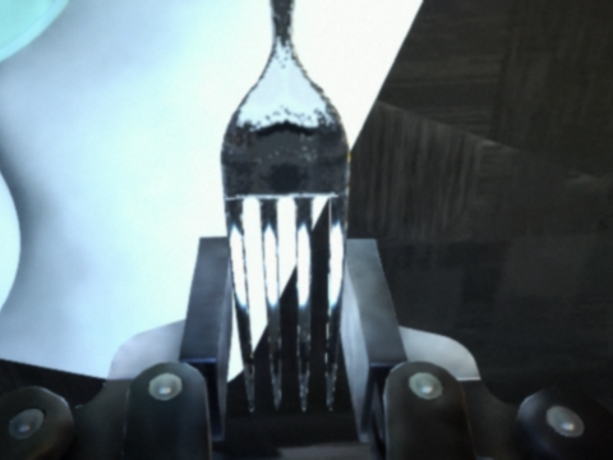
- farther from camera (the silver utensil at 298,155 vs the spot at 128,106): The spot at 128,106
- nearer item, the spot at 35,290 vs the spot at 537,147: The spot at 35,290
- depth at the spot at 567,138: 99.3 cm
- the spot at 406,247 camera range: 109.6 cm
